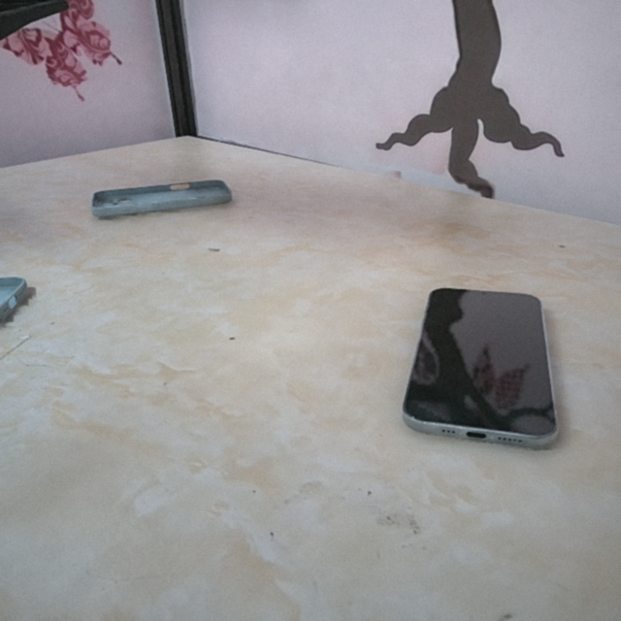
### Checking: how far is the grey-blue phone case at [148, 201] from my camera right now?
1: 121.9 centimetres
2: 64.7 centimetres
2: 64.7 centimetres

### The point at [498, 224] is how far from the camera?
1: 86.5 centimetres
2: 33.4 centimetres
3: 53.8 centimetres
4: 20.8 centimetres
3: 53.8 centimetres

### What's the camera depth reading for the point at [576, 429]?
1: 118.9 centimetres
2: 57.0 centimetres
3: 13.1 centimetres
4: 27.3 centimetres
4: 27.3 centimetres

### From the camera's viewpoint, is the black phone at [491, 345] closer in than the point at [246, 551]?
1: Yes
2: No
2: No

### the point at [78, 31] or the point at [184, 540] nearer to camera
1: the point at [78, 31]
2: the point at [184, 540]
2: the point at [184, 540]

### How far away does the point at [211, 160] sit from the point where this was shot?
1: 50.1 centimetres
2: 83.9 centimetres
2: 83.9 centimetres

